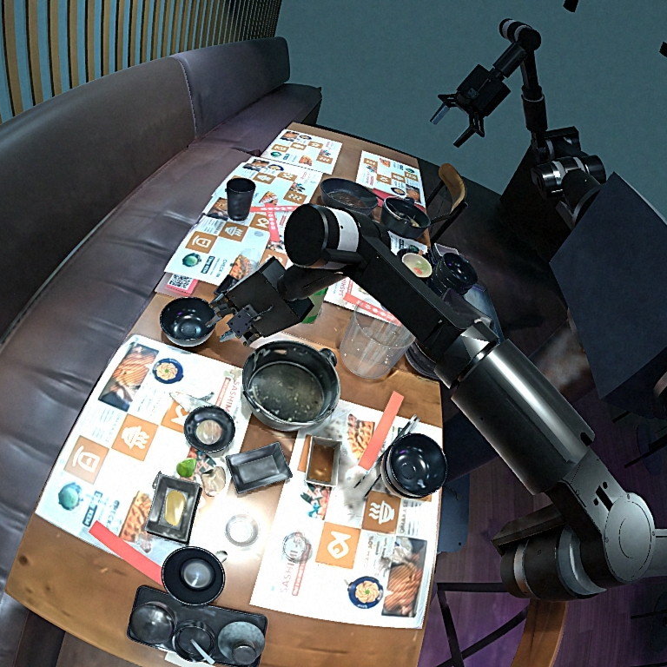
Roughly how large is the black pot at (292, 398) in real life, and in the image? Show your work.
True size ≈ 17.4 cm
Opposite edges: (243, 386), (340, 386)
Size in the image = 340 - 243 = 97 px
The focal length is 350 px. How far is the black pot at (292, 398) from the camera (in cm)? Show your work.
Distance = focal length * true size / size in the image = 350 * 17.4 / 97 = 62.8 cm
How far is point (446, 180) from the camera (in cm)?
142.1
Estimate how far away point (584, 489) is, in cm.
16.6
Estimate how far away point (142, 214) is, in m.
1.38
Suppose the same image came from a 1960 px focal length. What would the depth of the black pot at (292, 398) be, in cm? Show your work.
Distance = focal length * true size / size in the image = 1960 * 17.4 / 97 = 351.6 cm
